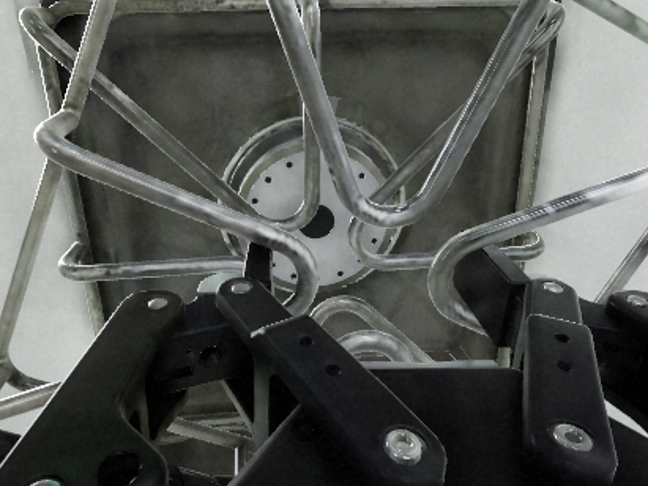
Question: Quick one: depth of point (254, 101)? (Unit: m) A rough figure will do.
Answer: 0.23 m.

Question: Point (275, 458) vs point (117, 299): is the first one nearer the camera?
Answer: Yes.

Question: is point (16, 193) further away than 0.5 m from cam
Answer: No.

Question: Estimate how far from the lens point (199, 98) is. (Unit: m) A rough figure will do.
Answer: 0.22 m.

Question: What is the depth value of point (410, 78)? (Unit: m) A rough figure will do.
Answer: 0.23 m.

Question: What depth does the camera see point (385, 262) at? (Unit: m) A rough figure will do.
Answer: 0.21 m.

